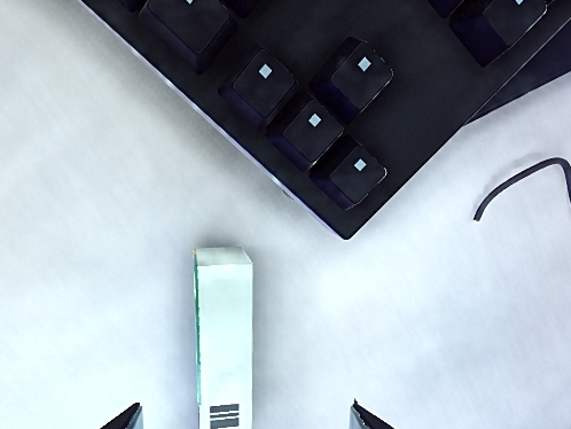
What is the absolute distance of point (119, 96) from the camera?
0.436 feet

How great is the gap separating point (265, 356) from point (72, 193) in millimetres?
105

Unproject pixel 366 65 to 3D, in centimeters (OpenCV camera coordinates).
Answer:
(2.1, -3.9, 11.0)

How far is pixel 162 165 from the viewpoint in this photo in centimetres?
14.0

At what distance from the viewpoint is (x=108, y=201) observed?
136 mm

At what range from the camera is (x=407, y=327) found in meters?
0.179

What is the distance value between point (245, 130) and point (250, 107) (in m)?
0.011

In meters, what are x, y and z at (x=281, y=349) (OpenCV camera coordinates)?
(-0.003, 0.061, 0.163)

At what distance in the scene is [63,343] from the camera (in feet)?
0.450

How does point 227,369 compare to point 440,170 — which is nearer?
point 227,369

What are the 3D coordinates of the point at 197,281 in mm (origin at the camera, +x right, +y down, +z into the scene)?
(-30, 23, 121)

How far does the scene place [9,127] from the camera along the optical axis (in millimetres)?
124

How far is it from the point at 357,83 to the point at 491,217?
10.8cm

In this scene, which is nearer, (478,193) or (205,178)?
(205,178)

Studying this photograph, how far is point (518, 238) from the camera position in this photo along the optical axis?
0.614ft

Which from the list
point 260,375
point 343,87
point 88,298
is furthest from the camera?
point 260,375

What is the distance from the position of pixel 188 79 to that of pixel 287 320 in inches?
4.11

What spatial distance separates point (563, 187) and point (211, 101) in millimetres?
166

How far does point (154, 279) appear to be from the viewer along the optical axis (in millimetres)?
144

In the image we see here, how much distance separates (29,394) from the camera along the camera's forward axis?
136 mm

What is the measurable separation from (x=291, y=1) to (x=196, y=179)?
6.6cm

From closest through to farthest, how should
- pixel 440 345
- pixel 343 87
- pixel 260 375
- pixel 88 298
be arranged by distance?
pixel 343 87 < pixel 88 298 < pixel 260 375 < pixel 440 345

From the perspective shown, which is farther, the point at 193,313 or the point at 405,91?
the point at 193,313
